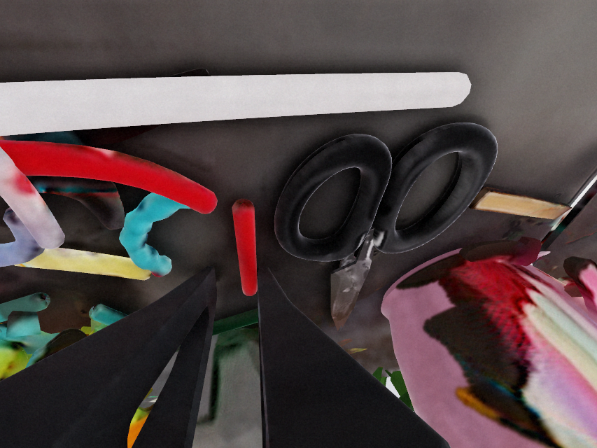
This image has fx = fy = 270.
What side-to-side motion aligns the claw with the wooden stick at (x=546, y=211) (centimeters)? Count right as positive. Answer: 12.2
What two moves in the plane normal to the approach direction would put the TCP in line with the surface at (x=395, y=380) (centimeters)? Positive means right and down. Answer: [11.9, 15.6]
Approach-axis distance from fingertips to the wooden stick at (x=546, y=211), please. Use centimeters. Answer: 1.6
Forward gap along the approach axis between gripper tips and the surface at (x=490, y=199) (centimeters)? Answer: 0.7
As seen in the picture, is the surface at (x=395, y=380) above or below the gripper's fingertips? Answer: below
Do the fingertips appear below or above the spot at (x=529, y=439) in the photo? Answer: above
